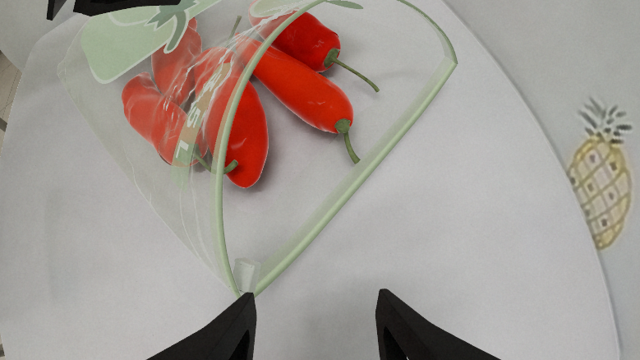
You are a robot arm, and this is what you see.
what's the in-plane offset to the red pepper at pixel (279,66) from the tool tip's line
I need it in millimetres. Left by 25 mm, then up by 91 mm.
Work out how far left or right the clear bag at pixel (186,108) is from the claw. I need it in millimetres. Left by 66 mm.
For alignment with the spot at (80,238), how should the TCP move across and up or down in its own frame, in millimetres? Left by 197 mm, then down by 22 mm.
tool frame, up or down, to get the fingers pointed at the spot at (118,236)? Down.
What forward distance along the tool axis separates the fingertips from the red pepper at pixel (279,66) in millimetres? 133 mm.
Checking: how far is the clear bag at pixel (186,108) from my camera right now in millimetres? 135 mm.
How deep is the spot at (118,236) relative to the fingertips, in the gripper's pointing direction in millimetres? 81 mm.
